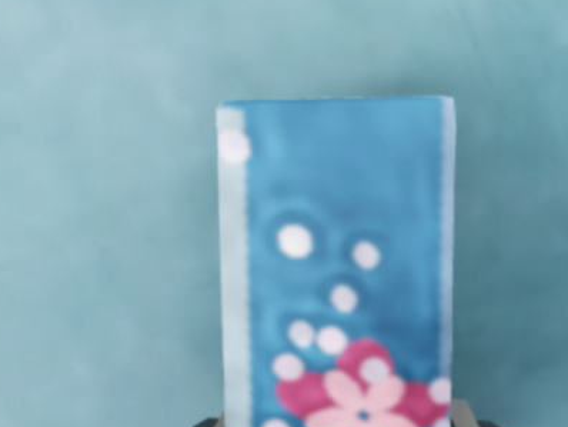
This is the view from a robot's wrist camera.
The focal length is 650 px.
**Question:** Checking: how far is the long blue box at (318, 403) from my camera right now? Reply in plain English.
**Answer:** I'd estimate 123 mm.

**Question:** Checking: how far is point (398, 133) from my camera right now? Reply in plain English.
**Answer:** I'd estimate 118 mm.

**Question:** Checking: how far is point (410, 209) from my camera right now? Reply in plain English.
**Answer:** I'd estimate 119 mm.

